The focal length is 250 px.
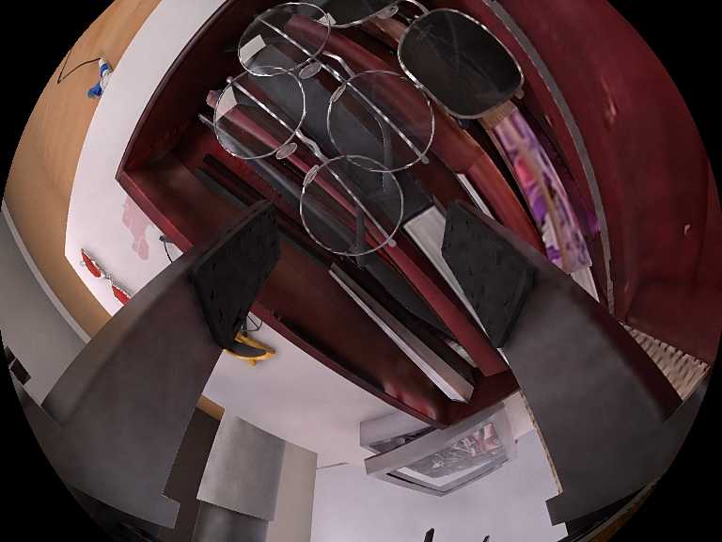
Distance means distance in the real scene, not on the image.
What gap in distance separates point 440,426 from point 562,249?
0.705ft

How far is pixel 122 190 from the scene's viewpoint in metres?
0.157

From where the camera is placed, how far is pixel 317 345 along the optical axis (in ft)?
0.534

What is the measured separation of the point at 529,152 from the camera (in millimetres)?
108

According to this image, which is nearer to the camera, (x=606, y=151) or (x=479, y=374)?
(x=606, y=151)

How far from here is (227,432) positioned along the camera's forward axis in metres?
0.383

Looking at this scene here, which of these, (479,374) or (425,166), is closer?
(425,166)

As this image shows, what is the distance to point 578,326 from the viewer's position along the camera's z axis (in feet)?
0.093

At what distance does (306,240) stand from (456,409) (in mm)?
237

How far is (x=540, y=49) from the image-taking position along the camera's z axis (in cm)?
6.7

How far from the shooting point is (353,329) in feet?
0.674

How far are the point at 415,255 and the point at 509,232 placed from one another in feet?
0.329

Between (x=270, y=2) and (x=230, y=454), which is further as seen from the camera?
(x=230, y=454)

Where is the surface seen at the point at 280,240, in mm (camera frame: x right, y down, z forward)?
(-58, -22, 176)

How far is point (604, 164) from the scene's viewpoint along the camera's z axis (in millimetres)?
87

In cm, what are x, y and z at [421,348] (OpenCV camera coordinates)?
(5.2, 6.6, 20.3)

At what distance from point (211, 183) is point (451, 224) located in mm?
154
